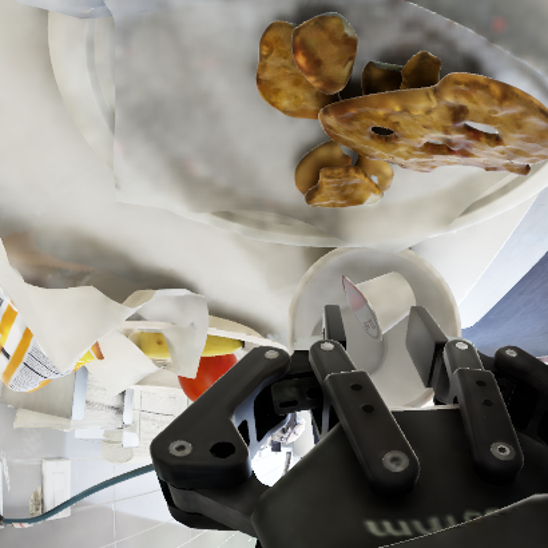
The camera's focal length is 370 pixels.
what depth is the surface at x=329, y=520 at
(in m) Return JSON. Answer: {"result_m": 0.06}
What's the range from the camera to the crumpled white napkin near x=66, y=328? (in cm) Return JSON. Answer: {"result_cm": 18}
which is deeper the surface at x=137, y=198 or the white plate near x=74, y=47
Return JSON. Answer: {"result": "surface at x=137, y=198"}
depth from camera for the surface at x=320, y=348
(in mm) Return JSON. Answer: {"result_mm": 120}
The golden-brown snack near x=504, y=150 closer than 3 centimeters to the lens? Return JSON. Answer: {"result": false}
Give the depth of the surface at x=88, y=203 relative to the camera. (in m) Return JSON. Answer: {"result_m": 0.15}
